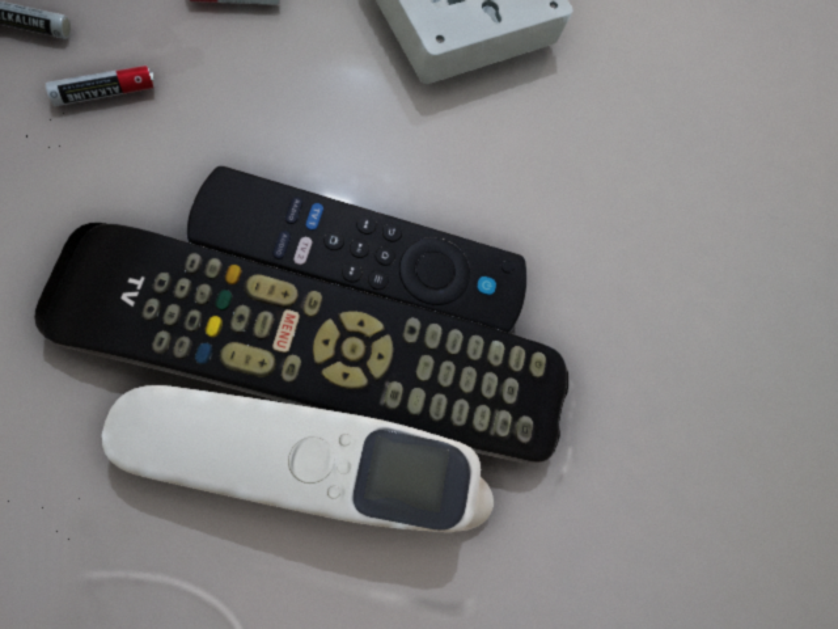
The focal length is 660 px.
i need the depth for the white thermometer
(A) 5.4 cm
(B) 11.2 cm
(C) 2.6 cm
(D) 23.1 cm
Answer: D
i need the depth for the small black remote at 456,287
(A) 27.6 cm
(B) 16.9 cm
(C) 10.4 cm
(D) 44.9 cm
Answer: A
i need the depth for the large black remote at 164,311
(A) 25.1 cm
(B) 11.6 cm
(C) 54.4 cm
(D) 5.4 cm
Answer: A
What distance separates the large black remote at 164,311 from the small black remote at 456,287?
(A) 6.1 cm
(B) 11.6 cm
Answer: B
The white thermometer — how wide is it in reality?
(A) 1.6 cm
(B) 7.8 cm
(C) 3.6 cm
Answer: C
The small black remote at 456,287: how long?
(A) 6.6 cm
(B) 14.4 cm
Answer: B
